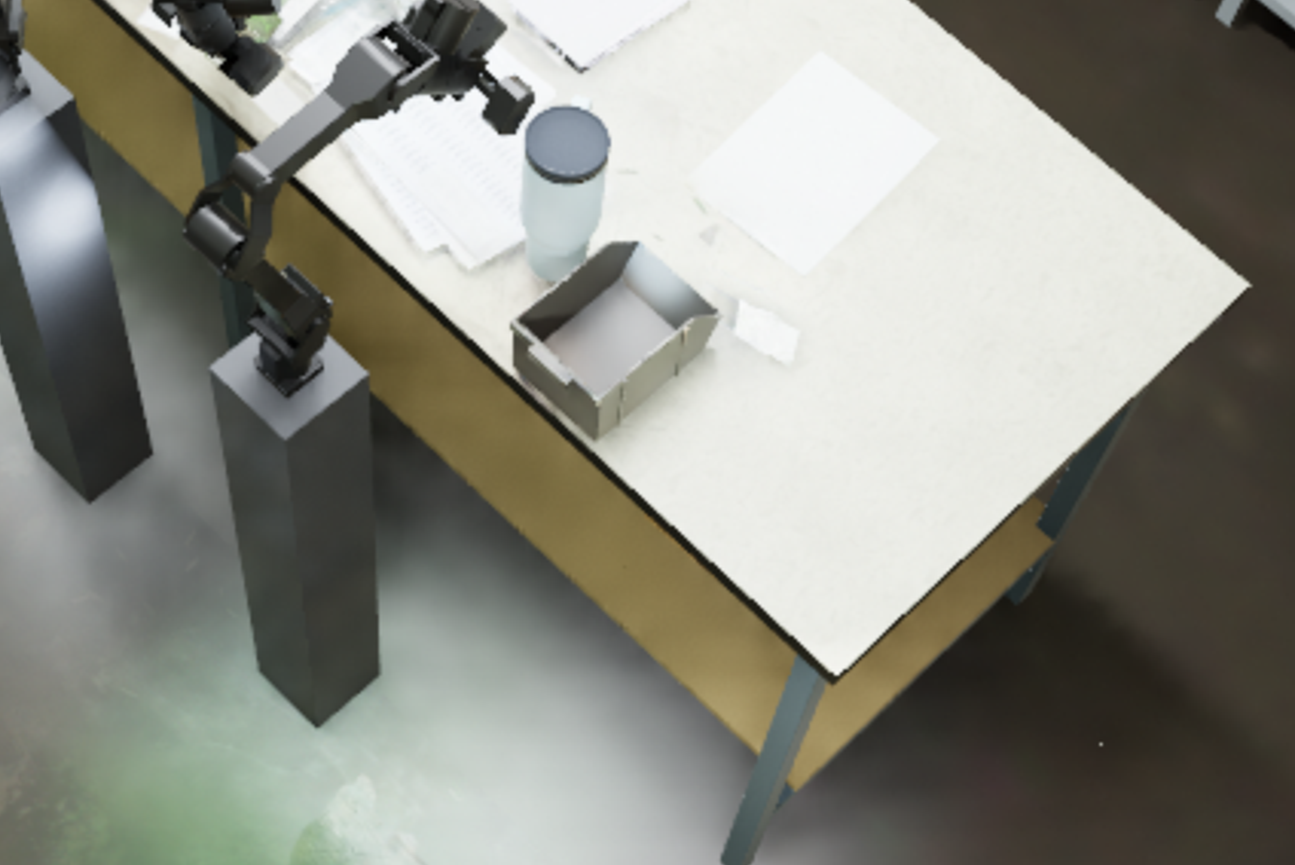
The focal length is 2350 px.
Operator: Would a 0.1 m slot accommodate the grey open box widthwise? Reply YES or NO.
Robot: NO
